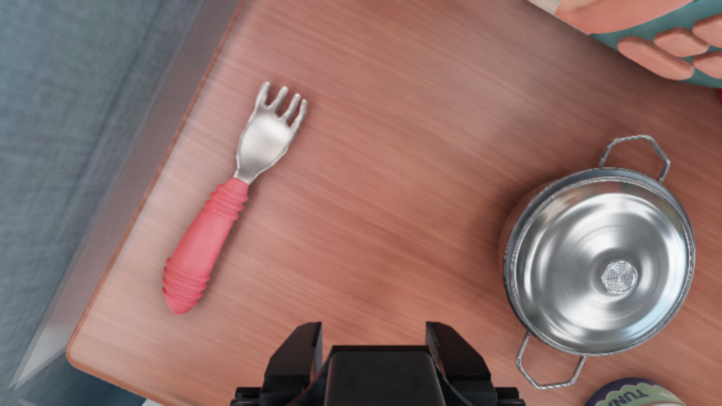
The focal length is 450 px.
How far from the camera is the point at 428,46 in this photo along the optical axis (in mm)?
242

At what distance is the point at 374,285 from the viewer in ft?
0.859

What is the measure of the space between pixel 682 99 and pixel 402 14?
16.4 centimetres

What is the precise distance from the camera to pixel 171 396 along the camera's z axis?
0.268 meters

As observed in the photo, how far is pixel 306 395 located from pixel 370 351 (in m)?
0.023

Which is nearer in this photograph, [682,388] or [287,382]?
[287,382]

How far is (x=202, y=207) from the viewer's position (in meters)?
0.251

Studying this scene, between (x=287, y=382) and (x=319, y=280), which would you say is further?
(x=319, y=280)

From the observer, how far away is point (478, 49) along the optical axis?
0.798ft

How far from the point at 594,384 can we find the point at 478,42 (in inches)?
8.53

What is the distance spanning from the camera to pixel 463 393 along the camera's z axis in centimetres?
14.5

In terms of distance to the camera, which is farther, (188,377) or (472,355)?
(188,377)

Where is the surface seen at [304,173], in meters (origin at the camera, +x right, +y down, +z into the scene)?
(-0.032, -0.016, 0.250)

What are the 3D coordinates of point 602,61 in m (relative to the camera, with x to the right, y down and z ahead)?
(0.132, -0.077, 0.246)

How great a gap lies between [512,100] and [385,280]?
12.4 cm

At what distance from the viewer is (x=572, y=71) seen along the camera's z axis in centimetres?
24.7

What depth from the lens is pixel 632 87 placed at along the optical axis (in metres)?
0.249
